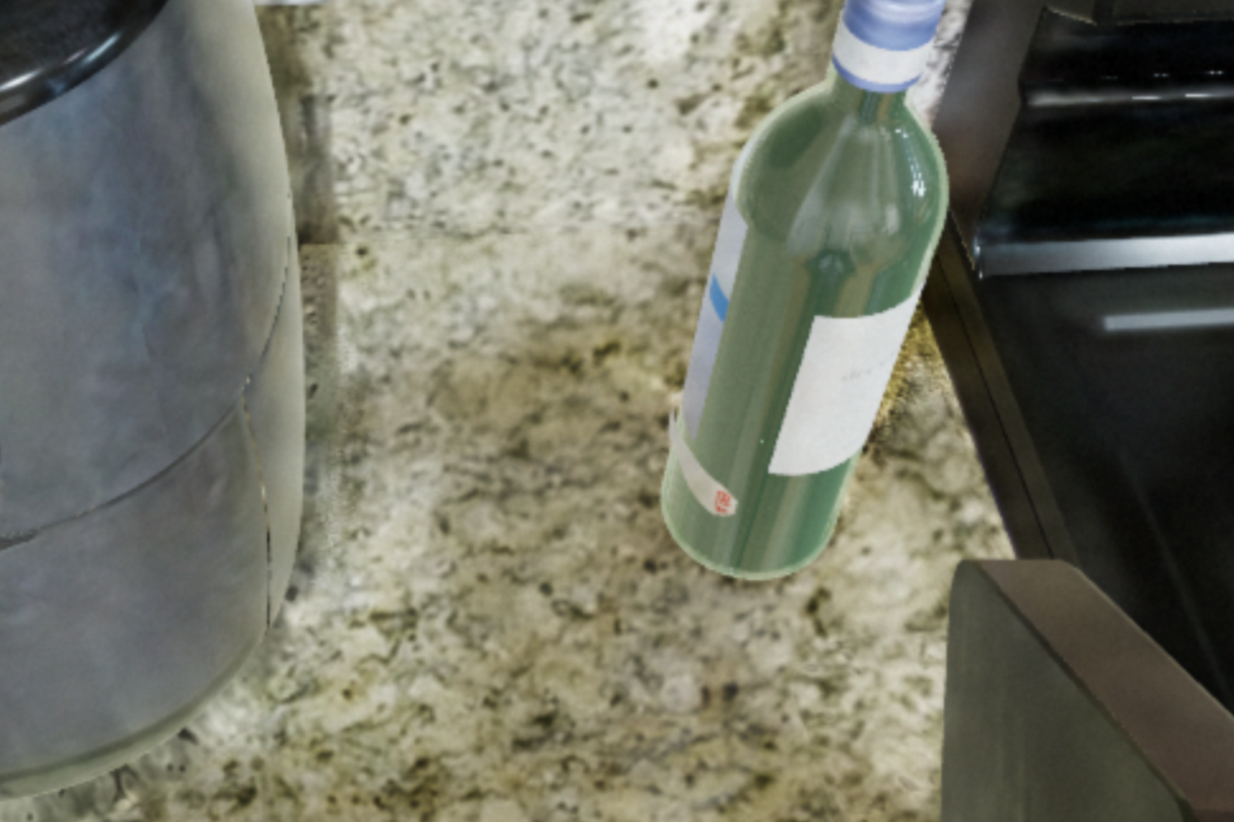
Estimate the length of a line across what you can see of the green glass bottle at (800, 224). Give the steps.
Real span ≈ 7.1 cm
Edges: (725, 205), (930, 257)
Span in the image = √((930 − 725)² + (257 − 205)²) = 211 px
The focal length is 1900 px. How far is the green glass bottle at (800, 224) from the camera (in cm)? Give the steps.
Depth = focal length × real span ÷ span in the image = 1900 × 7.1 ÷ 211 = 63.9 cm
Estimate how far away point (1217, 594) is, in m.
0.729
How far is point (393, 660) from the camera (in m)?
0.745
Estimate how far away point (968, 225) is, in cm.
82.3
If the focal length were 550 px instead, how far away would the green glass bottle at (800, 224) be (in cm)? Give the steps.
Depth = focal length × real span ÷ span in the image = 550 × 7.1 ÷ 211 = 18.5 cm
